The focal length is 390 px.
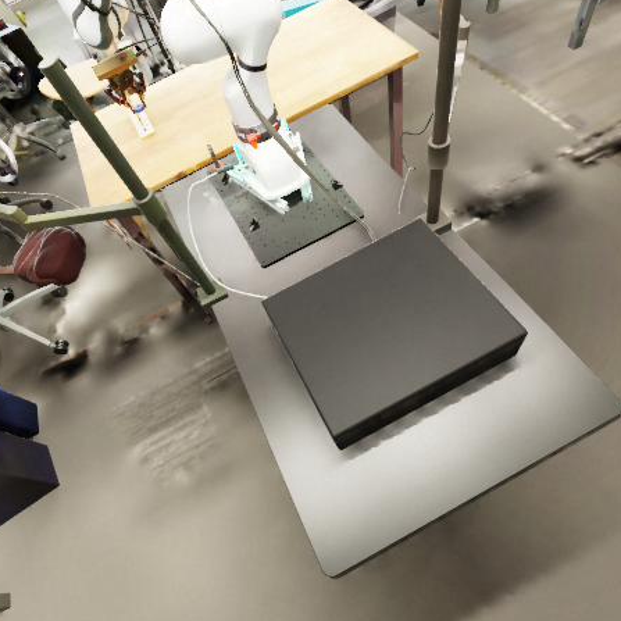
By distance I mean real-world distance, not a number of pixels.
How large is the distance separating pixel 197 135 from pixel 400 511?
4.385 feet

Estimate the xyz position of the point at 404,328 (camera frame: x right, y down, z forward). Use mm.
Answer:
(182, 38, 753)

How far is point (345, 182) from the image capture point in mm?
1148

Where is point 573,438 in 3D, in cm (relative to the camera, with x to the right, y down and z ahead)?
(46.5, 22.7, 66.8)

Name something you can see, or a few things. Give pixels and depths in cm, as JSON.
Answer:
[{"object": "maroon backpack", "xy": [35, 260], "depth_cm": 227.6}]

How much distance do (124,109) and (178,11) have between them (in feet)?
3.02

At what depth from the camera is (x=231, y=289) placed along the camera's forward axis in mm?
988

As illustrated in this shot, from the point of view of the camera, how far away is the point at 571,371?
2.406 feet

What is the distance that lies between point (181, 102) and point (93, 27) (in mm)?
437

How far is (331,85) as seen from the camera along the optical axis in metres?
1.42

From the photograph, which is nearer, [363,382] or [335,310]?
[363,382]

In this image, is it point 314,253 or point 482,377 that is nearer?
point 482,377

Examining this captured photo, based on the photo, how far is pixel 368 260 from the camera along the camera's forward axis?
0.86 meters

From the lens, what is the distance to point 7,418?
170.6 centimetres

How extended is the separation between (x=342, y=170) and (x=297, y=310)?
21.26 inches

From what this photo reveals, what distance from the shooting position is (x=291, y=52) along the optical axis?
1594mm

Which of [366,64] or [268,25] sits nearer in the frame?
[268,25]

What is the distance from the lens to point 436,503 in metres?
0.65
